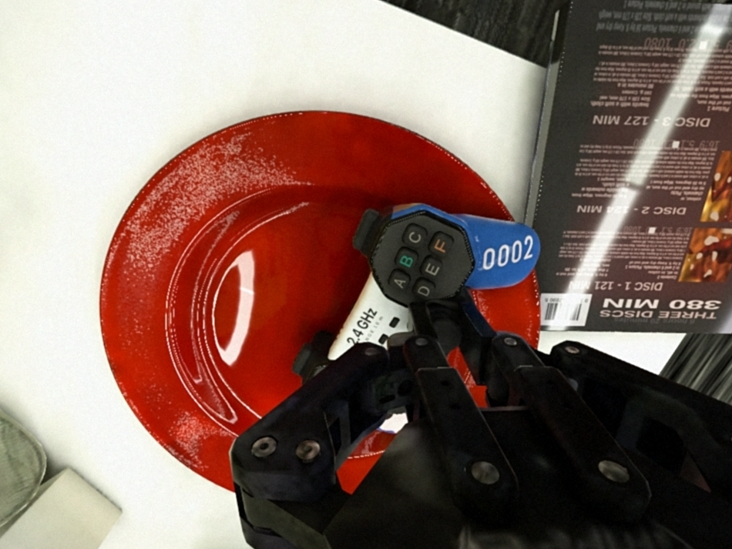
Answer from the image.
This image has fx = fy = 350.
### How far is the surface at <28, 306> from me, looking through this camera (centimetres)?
Around 22.2 cm.

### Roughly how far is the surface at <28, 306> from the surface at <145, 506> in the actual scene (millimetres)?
Around 177 mm.

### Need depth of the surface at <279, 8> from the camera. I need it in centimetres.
Around 17.8 cm.

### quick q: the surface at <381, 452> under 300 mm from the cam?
Yes.

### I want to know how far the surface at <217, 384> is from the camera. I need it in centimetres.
Around 23.3 cm.

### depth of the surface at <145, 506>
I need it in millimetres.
Around 272 mm.

